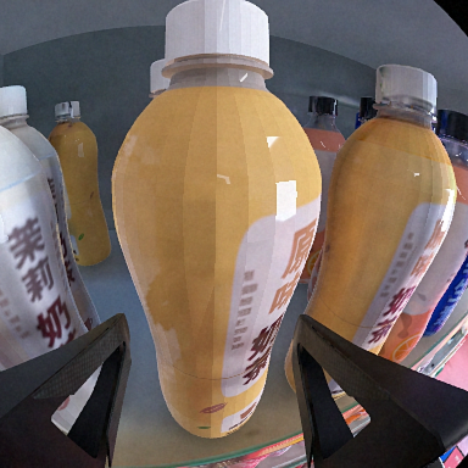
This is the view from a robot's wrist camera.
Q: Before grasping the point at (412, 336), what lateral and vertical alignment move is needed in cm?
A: 15.5 cm right and 4.9 cm down in the gripper frame.
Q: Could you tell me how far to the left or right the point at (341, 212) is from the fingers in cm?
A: Looks like 5.7 cm right.
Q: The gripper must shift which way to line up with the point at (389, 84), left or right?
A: Right, I think.
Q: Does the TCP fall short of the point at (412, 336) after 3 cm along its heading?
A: No
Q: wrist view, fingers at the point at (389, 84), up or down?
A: Up, toward the point at (389, 84).
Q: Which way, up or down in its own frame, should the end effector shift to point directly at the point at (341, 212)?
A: To aim directly at the point at (341, 212), the end effector must shift, in its own frame, up.
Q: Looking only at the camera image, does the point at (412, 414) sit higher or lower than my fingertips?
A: The point at (412, 414) is lower in the camera image.
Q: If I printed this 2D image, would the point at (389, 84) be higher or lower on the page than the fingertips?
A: In the 2D image, the point at (389, 84) appears higher than the fingertips.
